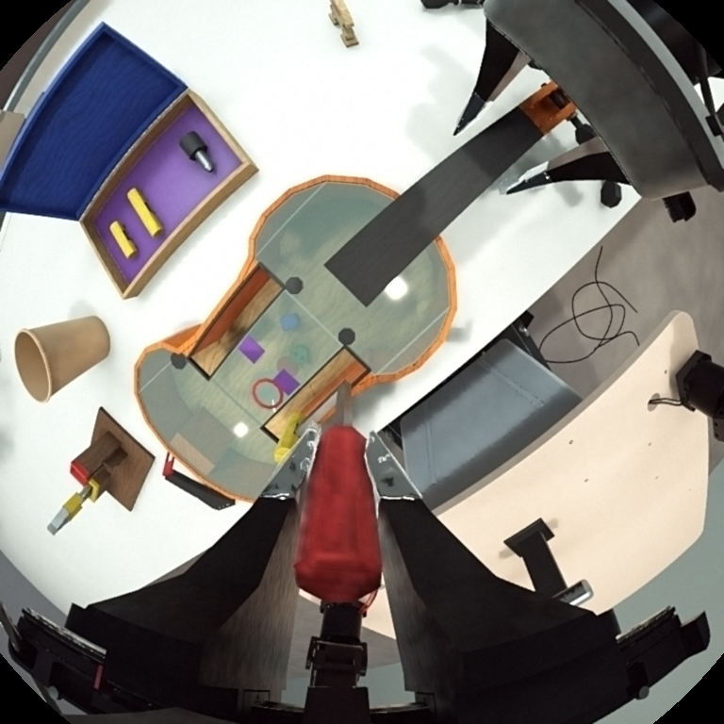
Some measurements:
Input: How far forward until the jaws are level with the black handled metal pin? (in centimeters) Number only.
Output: 17.9
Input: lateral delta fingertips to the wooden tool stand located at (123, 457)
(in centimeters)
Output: left 27.3
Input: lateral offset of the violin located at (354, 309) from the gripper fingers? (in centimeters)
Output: right 0.6
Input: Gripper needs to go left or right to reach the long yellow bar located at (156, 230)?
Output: left
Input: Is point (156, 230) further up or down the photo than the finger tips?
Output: up
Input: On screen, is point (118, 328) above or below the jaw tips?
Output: above
